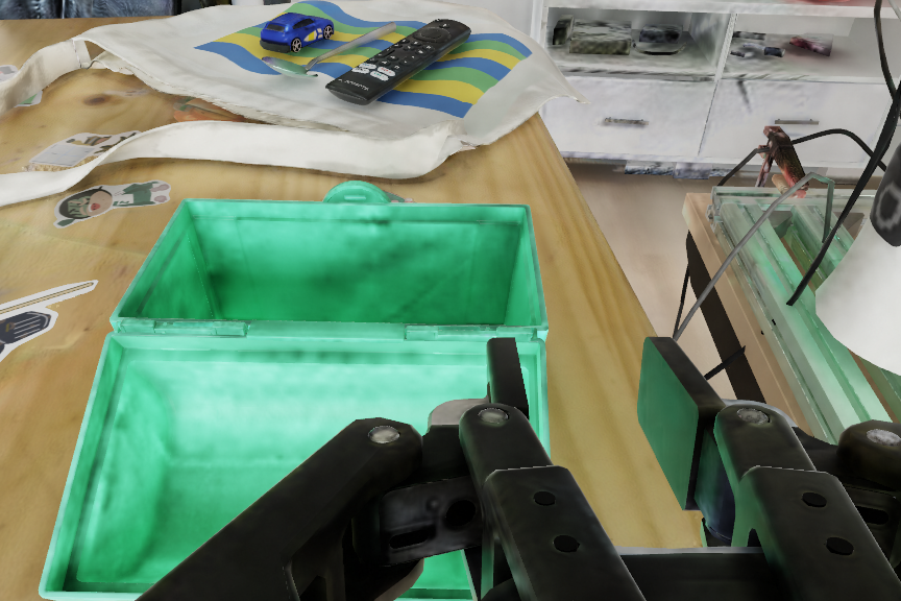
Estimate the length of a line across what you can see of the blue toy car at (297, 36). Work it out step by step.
Physical span: about 3.5 cm
Edge pixels: (297, 12), (297, 53)
Span in pixels = 53 - 12 = 41 px
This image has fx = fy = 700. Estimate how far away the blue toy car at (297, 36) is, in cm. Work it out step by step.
Depth = focal length * physical span / span in pixels = 700 * 3.5 / 41 = 59.8 cm
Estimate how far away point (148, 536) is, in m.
0.221
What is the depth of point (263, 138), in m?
0.426
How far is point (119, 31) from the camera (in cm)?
54.3
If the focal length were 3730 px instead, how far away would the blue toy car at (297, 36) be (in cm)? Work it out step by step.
Depth = focal length * physical span / span in pixels = 3730 * 3.5 / 41 = 318.4 cm
